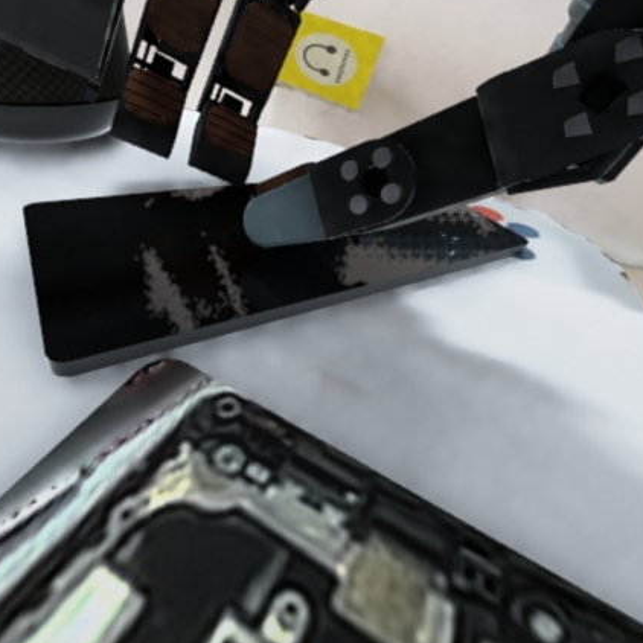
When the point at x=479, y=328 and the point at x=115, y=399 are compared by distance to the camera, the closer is the point at x=115, y=399.
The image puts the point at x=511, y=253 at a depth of 144 millimeters.
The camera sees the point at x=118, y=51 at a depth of 158 millimeters.
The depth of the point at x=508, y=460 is 81 millimeters.
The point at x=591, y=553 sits 71 millimeters from the camera.
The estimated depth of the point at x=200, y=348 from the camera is 89 millimeters.
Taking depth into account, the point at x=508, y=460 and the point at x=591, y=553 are 17 millimeters apart.
